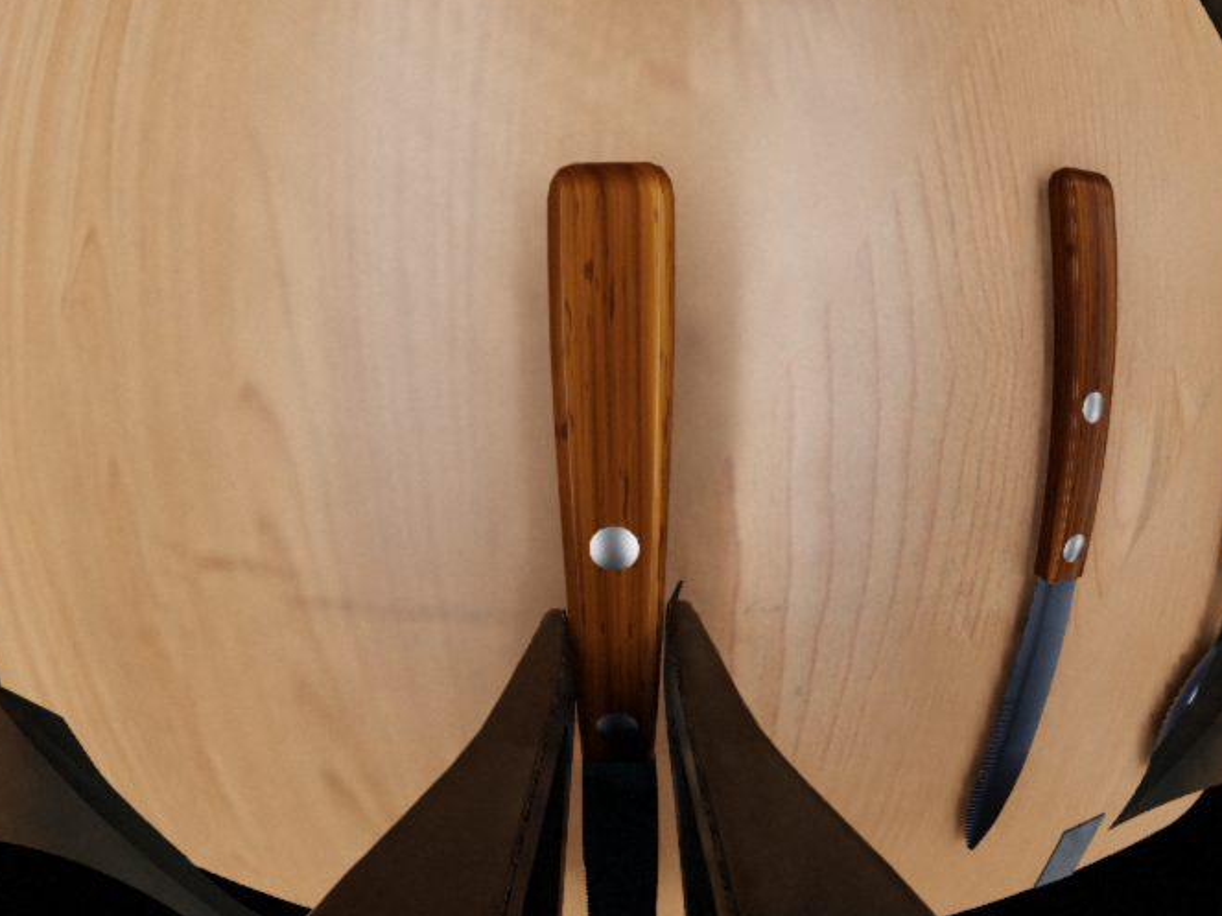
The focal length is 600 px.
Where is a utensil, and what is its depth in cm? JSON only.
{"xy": [622, 507], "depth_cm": 8.5}
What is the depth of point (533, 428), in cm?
12.4
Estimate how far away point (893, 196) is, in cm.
11.6
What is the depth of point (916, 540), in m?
0.12
